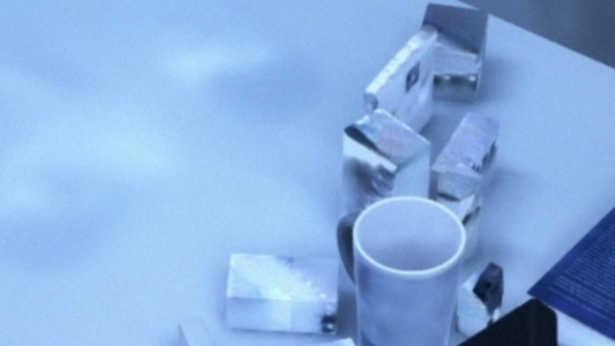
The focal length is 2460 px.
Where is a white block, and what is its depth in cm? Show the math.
Pixel: (278, 290)
Opposite edges: (225, 290), (338, 296)
Size in the image = √((338 - 225)² + (296 - 290)²) = 113 px
Real size ≈ 9.0 cm
Distance = focal length × real size / size in the image = 2460 × 9.0 / 113 = 195.9 cm
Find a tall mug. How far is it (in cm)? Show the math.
Pixel: (403, 276)
Opposite edges: (355, 297), (460, 275)
Size in the image = √((460 - 355)² + (297 - 275)²) = 107 px
Real size ≈ 8.4 cm
Distance = focal length × real size / size in the image = 2460 × 8.4 / 107 = 193.1 cm
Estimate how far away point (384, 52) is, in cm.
224.9
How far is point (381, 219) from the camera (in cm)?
192.4
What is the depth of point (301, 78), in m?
2.23
